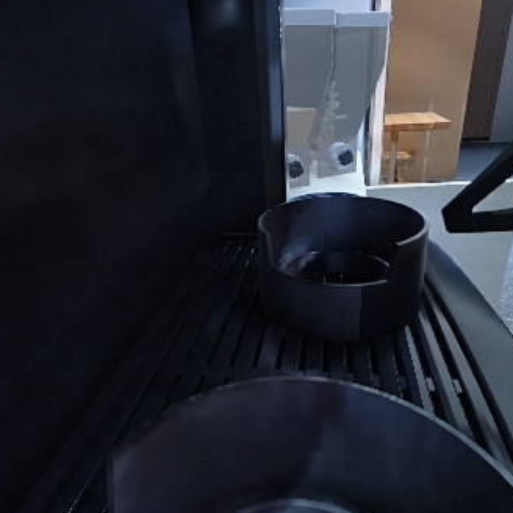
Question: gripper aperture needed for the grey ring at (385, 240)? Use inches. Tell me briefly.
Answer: About 2.6 inches across.

